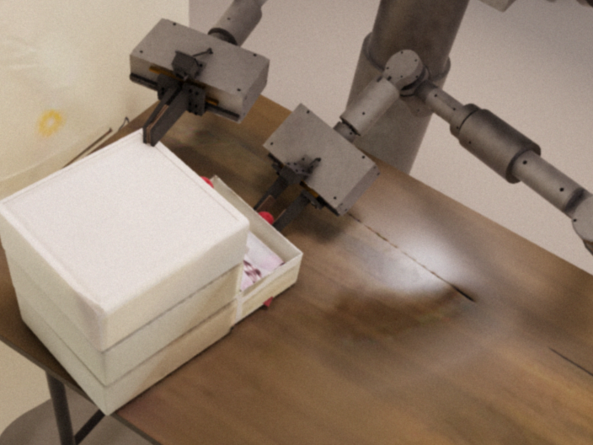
> Would you say the white drawer cabinet seen at 157,249 lies more than 40 centimeters from where the camera is?
A: No B: Yes
B
> How far into the scene is the point at 168,156, counting from the camera?
A: 138.6 centimeters B: 85.0 centimeters
B
> Which sits closer to the camera, the point at 176,167 or the point at 365,268, in this frame?
A: the point at 365,268 B: the point at 176,167
B
